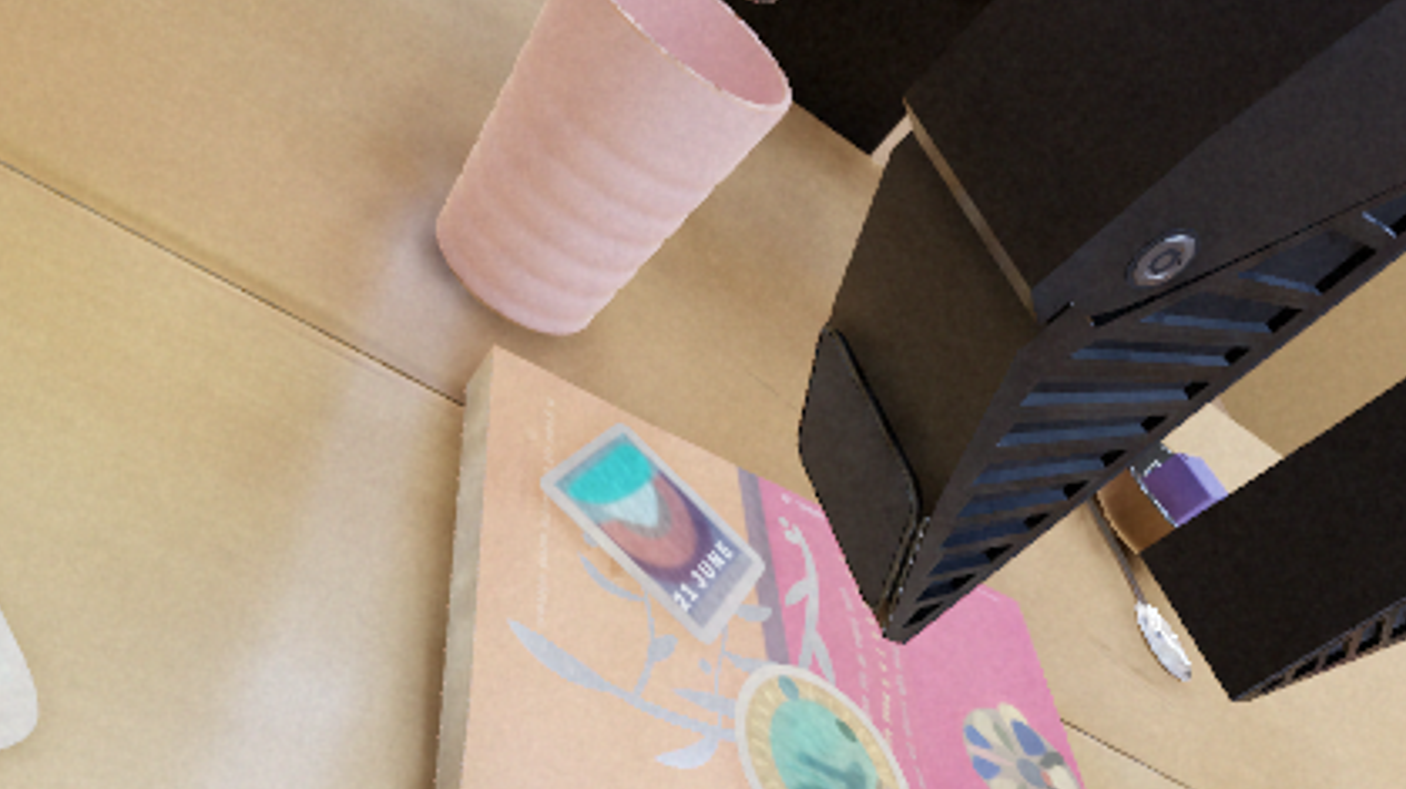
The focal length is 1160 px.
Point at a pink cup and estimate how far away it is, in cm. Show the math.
Pixel: (639, 129)
Edges: (513, 70), (677, 224)
Span in pixels = sqrt((677 - 513)^2 + (224 - 70)^2) = 225 px
Actual span: about 6.7 cm
Distance from the camera = focal length * actual span / span in pixels = 1160 * 6.7 / 225 = 34.5 cm
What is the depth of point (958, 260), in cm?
9.6
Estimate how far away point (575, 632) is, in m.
0.288
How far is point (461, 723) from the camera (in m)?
0.256
